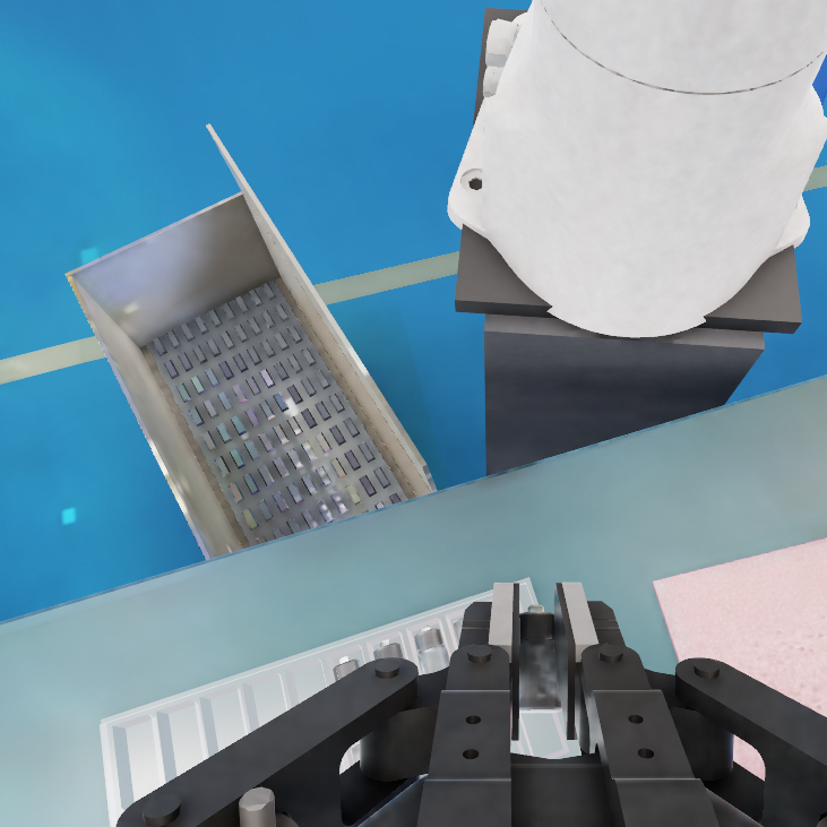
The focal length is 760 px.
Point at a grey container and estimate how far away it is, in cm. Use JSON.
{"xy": [293, 444], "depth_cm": 79.4}
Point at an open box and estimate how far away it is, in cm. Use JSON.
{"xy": [170, 275], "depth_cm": 78.1}
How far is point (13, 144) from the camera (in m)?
1.357
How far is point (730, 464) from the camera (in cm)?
34.9
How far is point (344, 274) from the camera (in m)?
1.262
